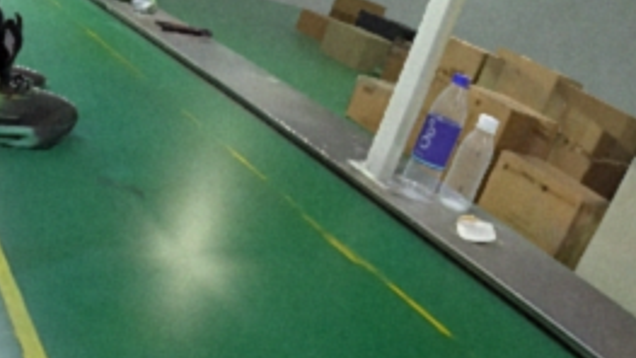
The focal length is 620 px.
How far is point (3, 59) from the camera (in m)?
0.73
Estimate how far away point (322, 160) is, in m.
1.14
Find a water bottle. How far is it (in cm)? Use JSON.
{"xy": [434, 151], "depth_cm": 102.9}
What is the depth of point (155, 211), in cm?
73.4
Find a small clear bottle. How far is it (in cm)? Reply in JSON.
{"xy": [480, 156], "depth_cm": 104.1}
